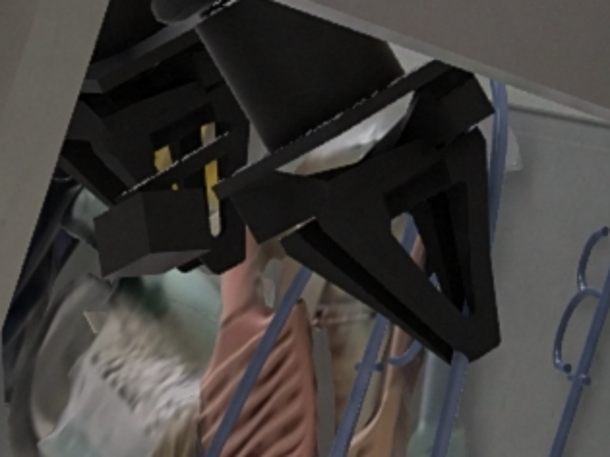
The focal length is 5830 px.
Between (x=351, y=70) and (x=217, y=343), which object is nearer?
(x=351, y=70)

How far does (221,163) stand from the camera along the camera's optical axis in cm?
232.1

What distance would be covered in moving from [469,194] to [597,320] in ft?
0.403

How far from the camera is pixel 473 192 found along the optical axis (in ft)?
6.855

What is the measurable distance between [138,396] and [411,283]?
406 millimetres

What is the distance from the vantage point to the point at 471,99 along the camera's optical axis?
6.777ft

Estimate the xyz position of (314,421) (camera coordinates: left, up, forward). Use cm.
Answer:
(-0.4, -7.7, 234.0)

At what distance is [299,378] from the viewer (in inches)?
92.87

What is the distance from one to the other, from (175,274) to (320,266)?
0.413 m

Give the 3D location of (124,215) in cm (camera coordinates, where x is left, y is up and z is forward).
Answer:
(6.3, 0.4, 204.3)

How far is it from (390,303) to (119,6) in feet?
0.824

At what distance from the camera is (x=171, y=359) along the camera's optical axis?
247.5 cm

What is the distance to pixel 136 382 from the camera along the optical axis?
2.476 m

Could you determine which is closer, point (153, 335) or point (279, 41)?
point (279, 41)

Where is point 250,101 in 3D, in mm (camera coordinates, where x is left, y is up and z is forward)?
(19, 45, 2079)

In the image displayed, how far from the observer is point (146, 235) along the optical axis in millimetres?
2029

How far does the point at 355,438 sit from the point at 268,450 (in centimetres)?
5.6

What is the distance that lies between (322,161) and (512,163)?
16.5 cm

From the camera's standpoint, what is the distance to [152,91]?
2.344 metres

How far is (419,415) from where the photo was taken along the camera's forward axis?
2.284 m
